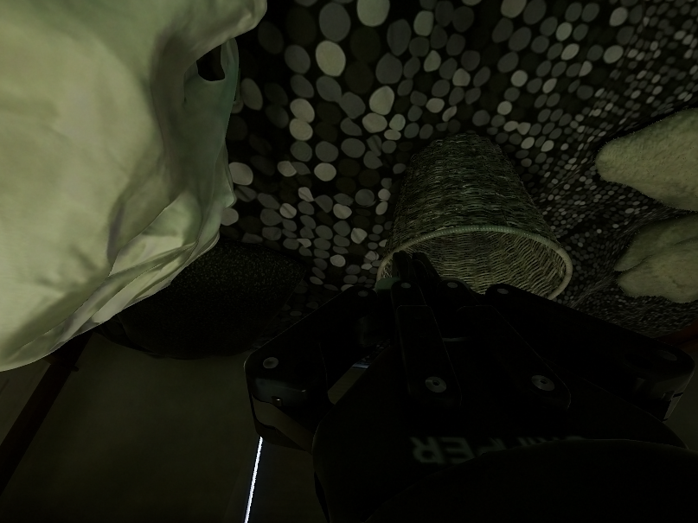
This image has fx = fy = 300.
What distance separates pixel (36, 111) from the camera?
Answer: Looks like 127 millimetres.
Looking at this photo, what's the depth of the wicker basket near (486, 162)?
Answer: It's about 486 millimetres away.
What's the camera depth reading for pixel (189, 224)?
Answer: Depth: 231 millimetres.
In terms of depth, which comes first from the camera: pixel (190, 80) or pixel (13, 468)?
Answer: Pixel (190, 80) is nearer the lens.
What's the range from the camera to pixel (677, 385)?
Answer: Close to 82 millimetres.
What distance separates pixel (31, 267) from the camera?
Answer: I'd say 151 millimetres.
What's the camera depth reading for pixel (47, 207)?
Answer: 144 millimetres or so.
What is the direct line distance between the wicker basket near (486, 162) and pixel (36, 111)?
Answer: About 510 millimetres, straight-line.
